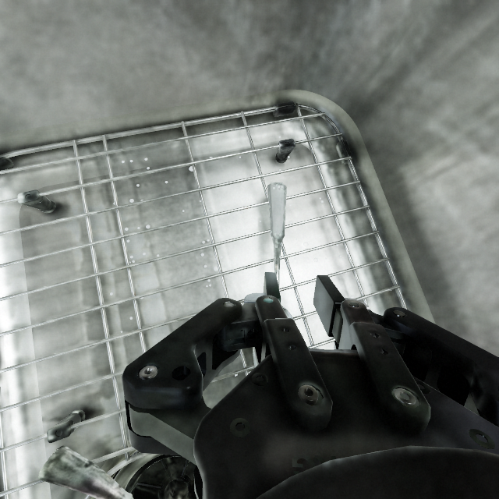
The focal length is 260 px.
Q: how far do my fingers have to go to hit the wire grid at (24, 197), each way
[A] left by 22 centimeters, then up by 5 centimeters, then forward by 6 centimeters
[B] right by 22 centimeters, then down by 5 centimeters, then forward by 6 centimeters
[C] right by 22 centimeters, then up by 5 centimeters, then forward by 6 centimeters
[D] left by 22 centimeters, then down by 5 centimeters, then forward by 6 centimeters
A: [A]
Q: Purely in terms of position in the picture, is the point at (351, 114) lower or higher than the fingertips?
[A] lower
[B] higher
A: [B]
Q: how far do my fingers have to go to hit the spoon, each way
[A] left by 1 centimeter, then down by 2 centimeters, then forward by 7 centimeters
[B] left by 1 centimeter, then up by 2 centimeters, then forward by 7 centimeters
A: [B]
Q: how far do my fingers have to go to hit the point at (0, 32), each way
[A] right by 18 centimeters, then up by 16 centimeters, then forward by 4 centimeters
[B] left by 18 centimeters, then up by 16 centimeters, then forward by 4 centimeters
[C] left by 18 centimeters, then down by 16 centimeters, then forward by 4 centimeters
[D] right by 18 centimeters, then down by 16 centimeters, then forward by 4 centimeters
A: [B]
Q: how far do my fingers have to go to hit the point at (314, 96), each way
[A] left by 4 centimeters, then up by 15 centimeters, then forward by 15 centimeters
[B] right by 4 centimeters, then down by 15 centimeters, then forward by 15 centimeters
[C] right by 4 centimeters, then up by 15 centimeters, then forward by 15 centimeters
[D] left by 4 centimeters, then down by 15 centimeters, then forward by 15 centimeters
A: [C]
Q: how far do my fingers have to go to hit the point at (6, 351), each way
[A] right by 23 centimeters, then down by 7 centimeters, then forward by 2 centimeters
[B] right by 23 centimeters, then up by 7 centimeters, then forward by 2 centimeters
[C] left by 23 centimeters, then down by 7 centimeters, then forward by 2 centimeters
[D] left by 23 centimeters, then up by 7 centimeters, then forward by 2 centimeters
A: [C]
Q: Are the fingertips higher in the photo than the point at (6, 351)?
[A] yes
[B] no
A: [A]
